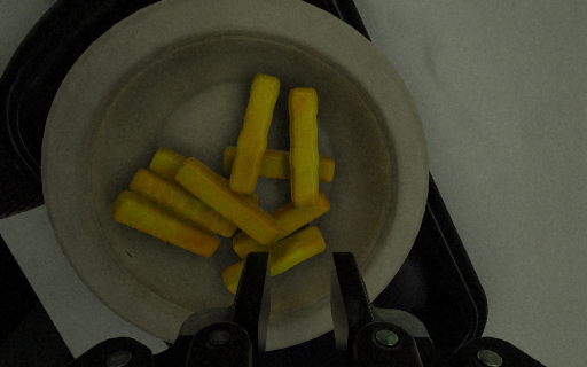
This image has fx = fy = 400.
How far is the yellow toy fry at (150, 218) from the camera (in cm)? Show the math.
Physical size ≈ 5.3 cm
Edge pixels: (114, 201), (215, 249)
Size in the image = √((215 - 114)² + (249 - 201)²) = 112 px
Distance = focal length · physical size / size in the image = 400 · 5.3 / 112 = 18.9 cm
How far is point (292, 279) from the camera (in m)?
0.207
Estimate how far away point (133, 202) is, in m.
0.168
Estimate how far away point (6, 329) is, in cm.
41.8
